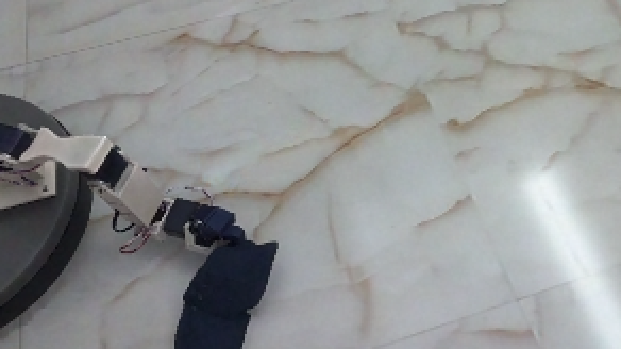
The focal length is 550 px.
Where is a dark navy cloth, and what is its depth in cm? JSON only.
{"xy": [215, 335], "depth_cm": 65.5}
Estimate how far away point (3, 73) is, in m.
0.883
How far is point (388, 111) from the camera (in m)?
0.838
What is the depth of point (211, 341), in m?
0.651
